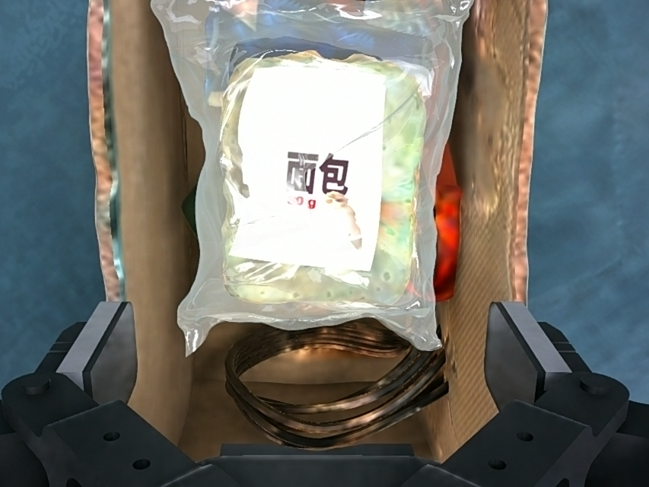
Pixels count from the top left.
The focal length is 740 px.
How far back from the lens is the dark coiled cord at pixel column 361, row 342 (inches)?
16.0
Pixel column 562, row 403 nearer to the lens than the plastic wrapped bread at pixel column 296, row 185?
yes
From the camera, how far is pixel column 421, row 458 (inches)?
4.6
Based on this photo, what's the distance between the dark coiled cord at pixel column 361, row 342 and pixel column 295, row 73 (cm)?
20.0
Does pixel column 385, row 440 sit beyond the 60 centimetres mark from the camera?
no
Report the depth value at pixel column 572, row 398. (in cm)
13.2
